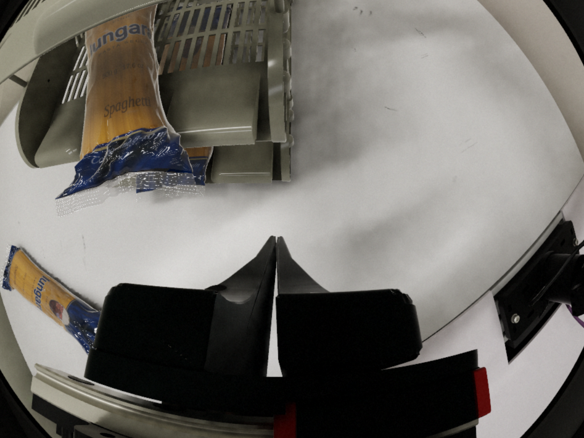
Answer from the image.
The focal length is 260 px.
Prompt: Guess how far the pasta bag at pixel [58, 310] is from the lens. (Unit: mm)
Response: Somewhere near 224 millimetres.

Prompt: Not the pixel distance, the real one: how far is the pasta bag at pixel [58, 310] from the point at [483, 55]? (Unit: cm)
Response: Roughly 71.0 centimetres in a straight line.

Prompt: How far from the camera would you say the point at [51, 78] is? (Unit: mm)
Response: It's roughly 151 millimetres from the lens.

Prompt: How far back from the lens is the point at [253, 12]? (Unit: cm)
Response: About 28.3 centimetres.

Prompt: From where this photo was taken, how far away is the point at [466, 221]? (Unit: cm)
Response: 25.7 centimetres from the camera.

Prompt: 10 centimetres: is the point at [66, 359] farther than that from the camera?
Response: Yes

